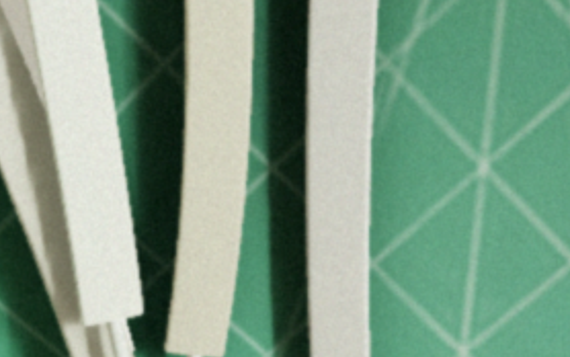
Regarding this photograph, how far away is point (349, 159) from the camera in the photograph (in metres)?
0.176

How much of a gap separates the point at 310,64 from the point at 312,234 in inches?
1.14

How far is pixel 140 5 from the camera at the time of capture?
0.171 meters

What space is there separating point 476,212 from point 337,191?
0.091 ft

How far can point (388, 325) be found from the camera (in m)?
0.197

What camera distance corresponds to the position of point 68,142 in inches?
6.40

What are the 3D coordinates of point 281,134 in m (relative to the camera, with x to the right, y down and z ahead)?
(-0.001, -0.007, 0.182)

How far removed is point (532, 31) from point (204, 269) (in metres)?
0.065

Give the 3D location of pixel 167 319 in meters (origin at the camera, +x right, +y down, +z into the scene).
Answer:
(-0.021, 0.025, 0.192)

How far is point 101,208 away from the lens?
0.168 metres

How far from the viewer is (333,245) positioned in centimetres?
18.2

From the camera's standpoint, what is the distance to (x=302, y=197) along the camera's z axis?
18.6 cm

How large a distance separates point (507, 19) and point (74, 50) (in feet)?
0.227

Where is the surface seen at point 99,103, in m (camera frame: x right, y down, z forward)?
(-0.028, -0.011, 0.163)

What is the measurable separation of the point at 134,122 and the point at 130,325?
0.038 meters

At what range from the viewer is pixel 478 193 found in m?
0.190

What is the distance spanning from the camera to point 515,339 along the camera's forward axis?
201 mm
